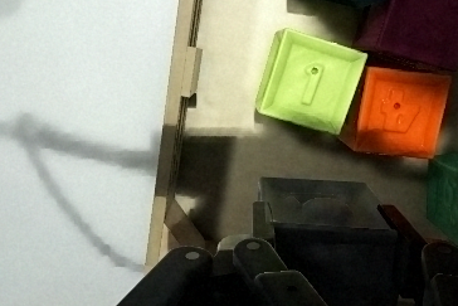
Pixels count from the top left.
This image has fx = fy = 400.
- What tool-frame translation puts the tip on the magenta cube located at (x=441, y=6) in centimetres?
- 8.3 centimetres to the right, then 9.4 centimetres up, then 9.4 centimetres forward
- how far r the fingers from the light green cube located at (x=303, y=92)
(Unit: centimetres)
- 10.0 centimetres
